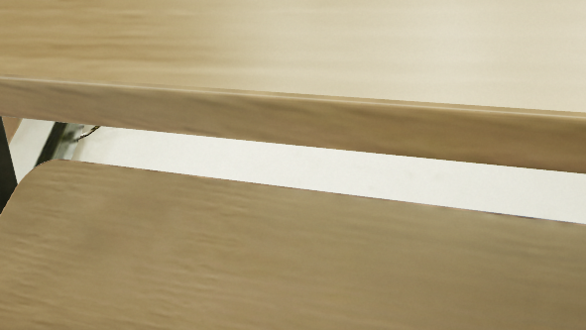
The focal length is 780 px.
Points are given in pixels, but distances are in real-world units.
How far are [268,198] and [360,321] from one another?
6.3 centimetres

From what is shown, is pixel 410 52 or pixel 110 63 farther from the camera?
pixel 110 63

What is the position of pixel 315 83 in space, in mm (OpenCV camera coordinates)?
(4, -14, 136)

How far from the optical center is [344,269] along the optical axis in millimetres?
262

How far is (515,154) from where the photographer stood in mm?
127

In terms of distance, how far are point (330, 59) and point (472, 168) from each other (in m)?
0.98

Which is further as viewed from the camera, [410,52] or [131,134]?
[131,134]

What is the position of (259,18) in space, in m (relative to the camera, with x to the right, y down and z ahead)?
(-0.006, -0.028, 0.151)

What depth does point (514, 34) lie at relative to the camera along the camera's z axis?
0.13 m

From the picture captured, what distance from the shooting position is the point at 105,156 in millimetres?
1340

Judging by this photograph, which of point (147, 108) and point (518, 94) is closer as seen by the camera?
point (518, 94)

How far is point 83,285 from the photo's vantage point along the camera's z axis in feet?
0.97

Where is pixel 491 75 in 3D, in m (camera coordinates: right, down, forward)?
(0.032, -0.014, 0.124)

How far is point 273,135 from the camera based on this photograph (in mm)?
149

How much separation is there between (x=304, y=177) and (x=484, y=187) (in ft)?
0.88

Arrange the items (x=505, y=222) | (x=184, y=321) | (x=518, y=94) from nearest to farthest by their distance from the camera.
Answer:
(x=518, y=94), (x=505, y=222), (x=184, y=321)

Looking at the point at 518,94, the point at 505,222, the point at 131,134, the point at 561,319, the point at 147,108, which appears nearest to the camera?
the point at 518,94

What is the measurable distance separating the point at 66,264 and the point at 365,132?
201 millimetres

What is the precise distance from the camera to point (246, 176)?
1.21m

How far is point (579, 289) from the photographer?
0.760ft

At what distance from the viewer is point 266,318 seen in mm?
262

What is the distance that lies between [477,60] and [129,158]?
1231 mm
